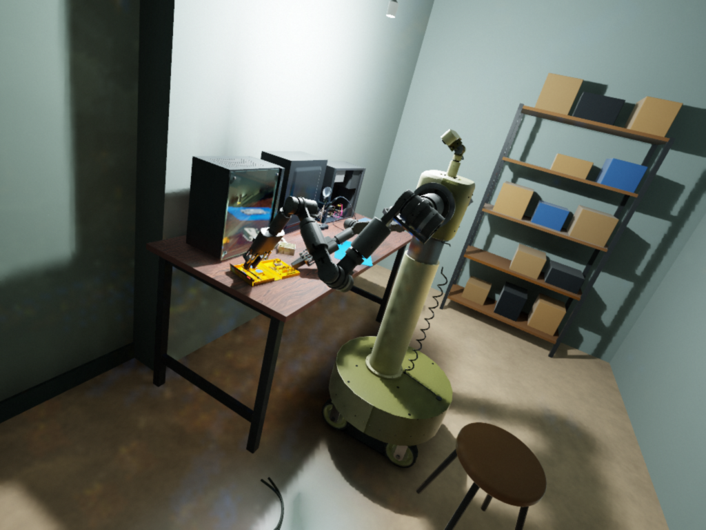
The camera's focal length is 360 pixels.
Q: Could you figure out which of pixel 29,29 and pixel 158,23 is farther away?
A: pixel 158,23
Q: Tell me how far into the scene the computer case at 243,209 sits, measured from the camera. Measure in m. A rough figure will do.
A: 1.5 m
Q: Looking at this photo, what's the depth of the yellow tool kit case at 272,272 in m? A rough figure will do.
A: 1.5 m
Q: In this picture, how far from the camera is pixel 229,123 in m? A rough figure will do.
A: 1.7 m
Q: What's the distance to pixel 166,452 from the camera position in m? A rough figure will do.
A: 1.5 m
